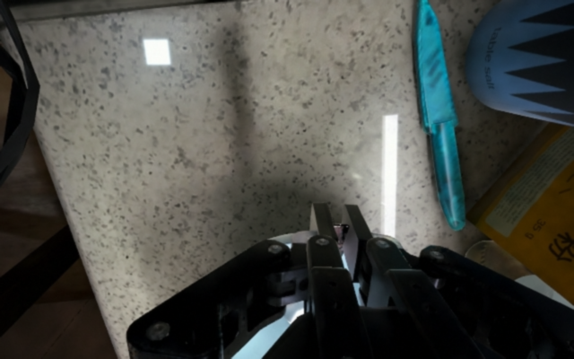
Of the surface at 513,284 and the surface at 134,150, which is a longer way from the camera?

surface at 134,150

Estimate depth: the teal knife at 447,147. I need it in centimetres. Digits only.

24.8

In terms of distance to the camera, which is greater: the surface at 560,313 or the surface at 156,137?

surface at 156,137

